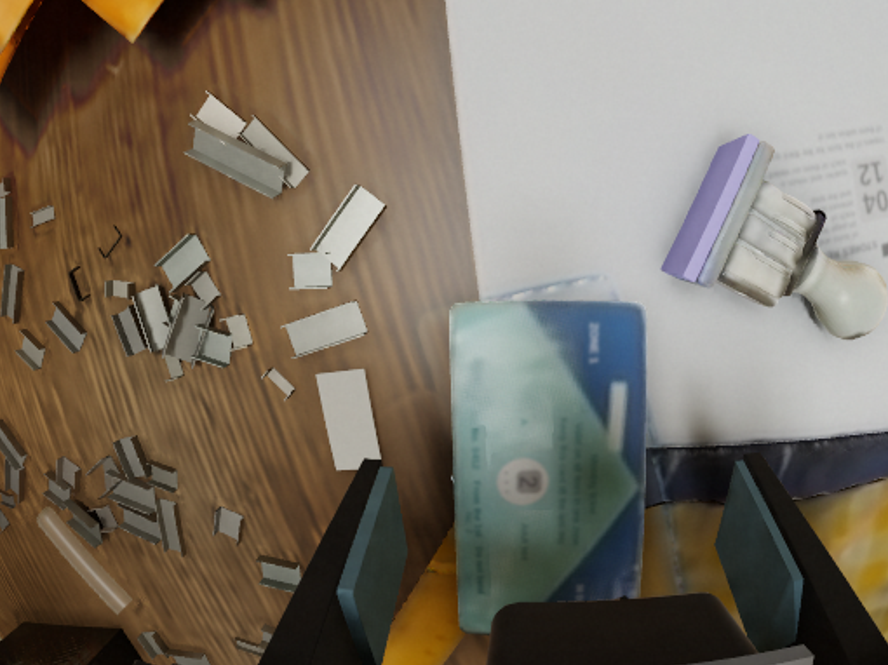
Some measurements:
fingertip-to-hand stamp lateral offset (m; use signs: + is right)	0.056
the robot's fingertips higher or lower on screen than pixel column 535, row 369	lower
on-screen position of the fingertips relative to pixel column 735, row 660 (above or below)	above
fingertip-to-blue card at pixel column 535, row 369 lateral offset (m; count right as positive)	-0.006
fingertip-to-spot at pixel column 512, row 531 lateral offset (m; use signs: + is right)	-0.014
